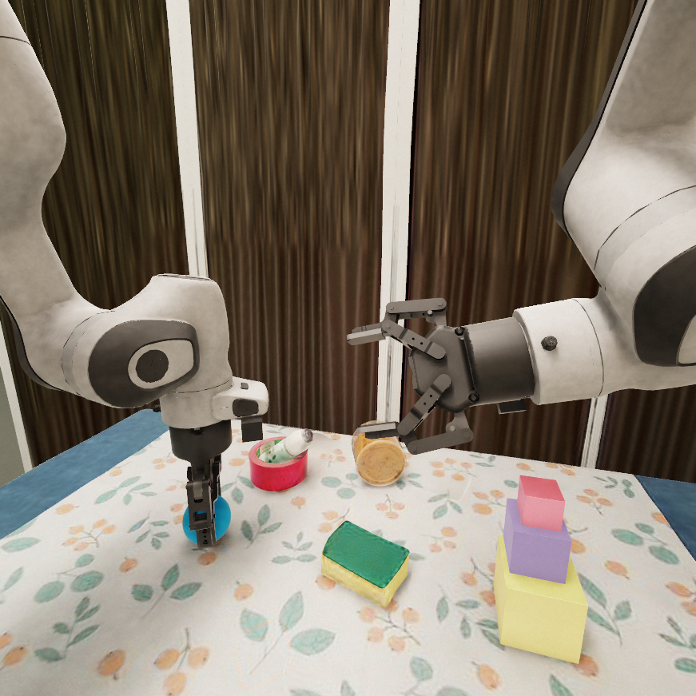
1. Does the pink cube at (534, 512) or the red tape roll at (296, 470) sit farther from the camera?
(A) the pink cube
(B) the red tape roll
(B)
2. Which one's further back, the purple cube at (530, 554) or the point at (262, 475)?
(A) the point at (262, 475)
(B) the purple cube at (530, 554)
(A)
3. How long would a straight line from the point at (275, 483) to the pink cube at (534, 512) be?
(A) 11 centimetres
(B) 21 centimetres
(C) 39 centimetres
(C)
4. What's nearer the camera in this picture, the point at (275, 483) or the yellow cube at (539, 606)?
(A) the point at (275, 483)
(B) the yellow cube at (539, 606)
(B)
